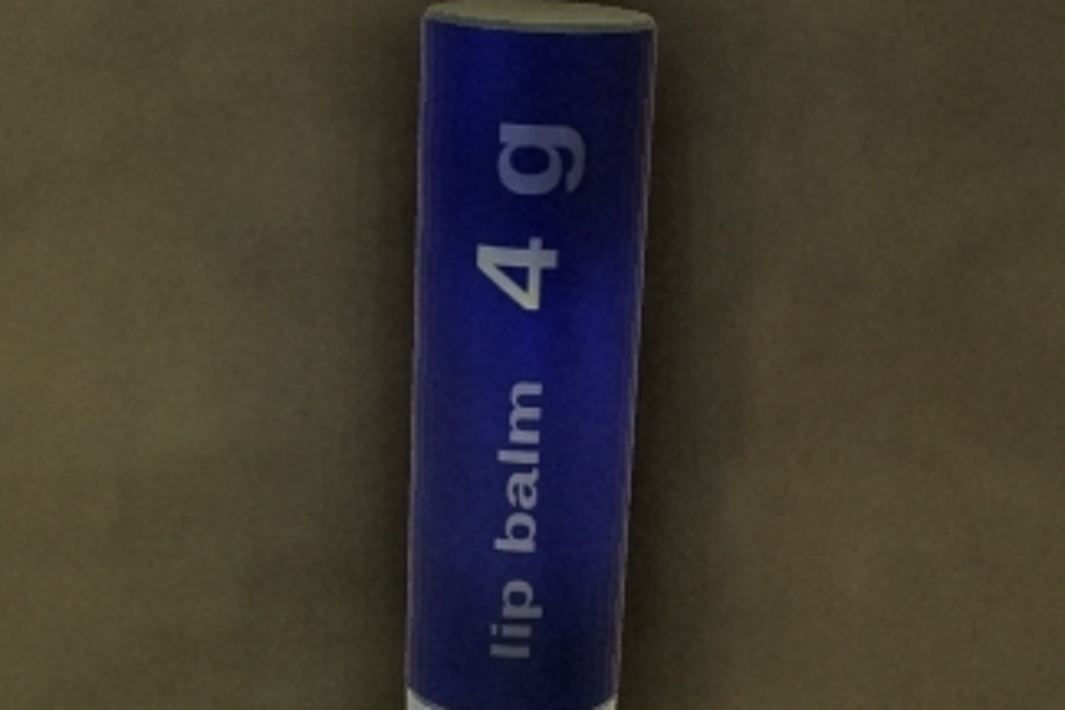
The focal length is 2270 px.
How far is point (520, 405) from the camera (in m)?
0.165
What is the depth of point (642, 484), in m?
0.186
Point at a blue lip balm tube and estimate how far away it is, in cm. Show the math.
Pixel: (557, 83)
Edges: (522, 656), (540, 0)
Span in the image = √((540 − 522)² + (656 − 0)²) = 656 px
Real span ≈ 4.8 cm
Distance from the camera = focal length × real span ÷ span in the image = 2270 × 4.8 ÷ 656 = 16.6 cm
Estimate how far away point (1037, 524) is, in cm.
18.7
